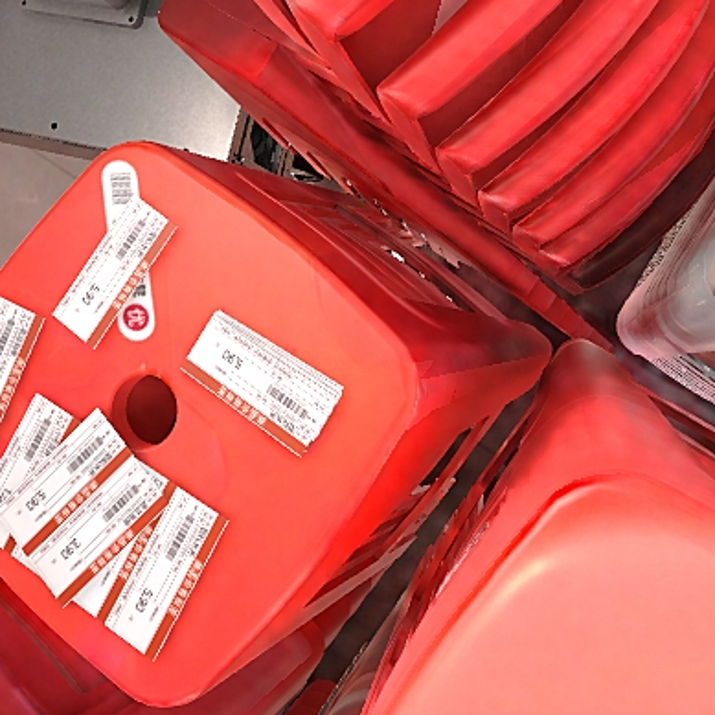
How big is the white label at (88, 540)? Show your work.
Physical span ≈ 9.2 cm
Endpoints: (46, 582), (151, 479)
Span in pixels = √((151 − 46)² + (582 − 479)²) = 147 px
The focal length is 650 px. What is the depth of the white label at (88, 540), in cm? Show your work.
Distance from the camera = focal length × physical span ÷ span in pixels = 650 × 9.2 ÷ 147 = 40.7 cm
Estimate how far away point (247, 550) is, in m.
0.38
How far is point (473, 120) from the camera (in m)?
0.39
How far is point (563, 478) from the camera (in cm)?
29.1
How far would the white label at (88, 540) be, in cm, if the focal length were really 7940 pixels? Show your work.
Distance from the camera = focal length × physical span ÷ span in pixels = 7940 × 9.2 ÷ 147 = 496.9 cm
